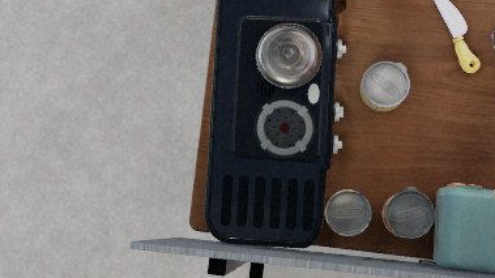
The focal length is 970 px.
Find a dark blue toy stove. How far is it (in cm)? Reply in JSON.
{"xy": [251, 165], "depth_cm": 138.4}
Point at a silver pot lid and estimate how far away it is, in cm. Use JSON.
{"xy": [285, 67], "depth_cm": 137.2}
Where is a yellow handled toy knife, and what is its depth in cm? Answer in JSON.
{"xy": [459, 24], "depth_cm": 141.8}
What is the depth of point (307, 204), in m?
1.37
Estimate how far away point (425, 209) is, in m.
1.33
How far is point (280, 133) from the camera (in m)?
1.38
